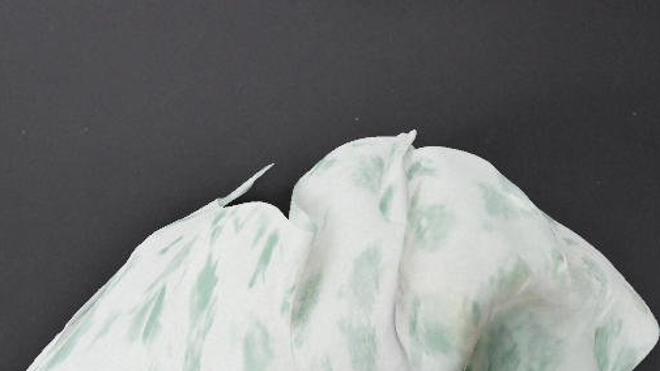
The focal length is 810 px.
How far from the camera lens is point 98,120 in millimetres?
281

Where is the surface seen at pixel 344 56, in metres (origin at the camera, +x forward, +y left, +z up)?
(0.289, -0.005, 0.046)

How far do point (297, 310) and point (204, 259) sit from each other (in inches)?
1.61

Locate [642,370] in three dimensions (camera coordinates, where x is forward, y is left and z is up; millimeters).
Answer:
(248, -94, -56)

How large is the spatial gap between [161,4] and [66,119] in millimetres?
56

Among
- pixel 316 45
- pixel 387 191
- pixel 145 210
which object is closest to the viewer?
pixel 387 191

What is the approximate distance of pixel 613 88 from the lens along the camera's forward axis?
0.928 ft

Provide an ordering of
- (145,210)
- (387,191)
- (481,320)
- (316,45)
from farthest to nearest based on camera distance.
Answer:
(316,45) → (145,210) → (387,191) → (481,320)

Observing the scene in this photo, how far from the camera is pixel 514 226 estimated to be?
0.168 m

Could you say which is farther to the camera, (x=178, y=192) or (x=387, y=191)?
(x=178, y=192)

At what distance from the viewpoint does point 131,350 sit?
214mm

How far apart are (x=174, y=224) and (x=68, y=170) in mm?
53

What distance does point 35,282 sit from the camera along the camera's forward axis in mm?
260

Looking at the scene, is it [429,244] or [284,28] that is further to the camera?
[284,28]

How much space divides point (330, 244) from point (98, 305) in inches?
3.62

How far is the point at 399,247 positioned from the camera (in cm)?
15.7

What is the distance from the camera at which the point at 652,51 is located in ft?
0.944

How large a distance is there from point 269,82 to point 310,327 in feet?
0.469

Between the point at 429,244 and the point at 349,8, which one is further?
the point at 349,8

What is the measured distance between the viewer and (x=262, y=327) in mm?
174

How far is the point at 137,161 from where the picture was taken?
0.276 metres

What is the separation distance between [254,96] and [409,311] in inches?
6.00

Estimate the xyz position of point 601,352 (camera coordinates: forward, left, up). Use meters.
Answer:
(0.208, -0.069, -0.042)
